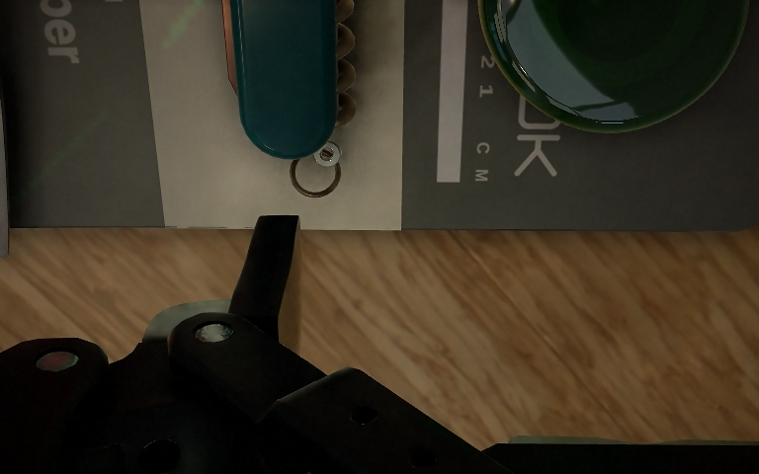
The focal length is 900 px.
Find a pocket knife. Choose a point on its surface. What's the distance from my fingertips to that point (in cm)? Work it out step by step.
Where the fingertips would meet: pixel (527, 237), depth ≈ 17.2 cm
Pocket knife: pixel (306, 84), depth ≈ 17.6 cm
Forward = object depth - fingertip depth = 17.6 - 17.2 = 0.4 cm
Right of the fingertips ≈ -4.3 cm
Down from the fingertips ≈ -3.0 cm
Straight-line distance = sqrt(forward^2 + right^2 + down^2) = sqrt(0.4^2 + (-4.3)^2 + (-3.0)^2) = 5.3 cm
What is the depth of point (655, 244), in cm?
21.4
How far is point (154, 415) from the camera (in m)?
0.109
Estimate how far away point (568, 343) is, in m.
0.227
